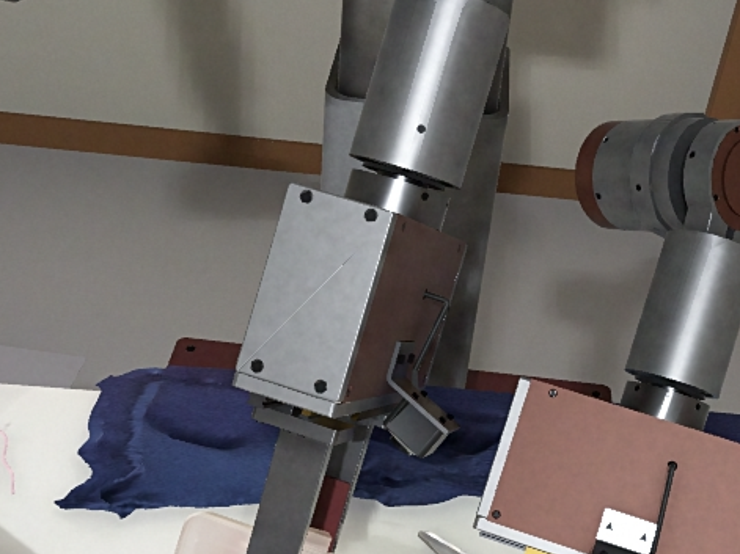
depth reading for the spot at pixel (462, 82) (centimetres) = 47.8
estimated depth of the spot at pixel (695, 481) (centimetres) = 54.1
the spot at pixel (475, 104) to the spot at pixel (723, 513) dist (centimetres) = 23.9
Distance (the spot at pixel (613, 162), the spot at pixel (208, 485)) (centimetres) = 32.0
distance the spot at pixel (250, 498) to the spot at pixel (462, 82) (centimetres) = 33.6
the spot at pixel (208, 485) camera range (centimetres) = 70.5
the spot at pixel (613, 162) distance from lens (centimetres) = 62.1
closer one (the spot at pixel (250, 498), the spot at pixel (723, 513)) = spot at pixel (723, 513)
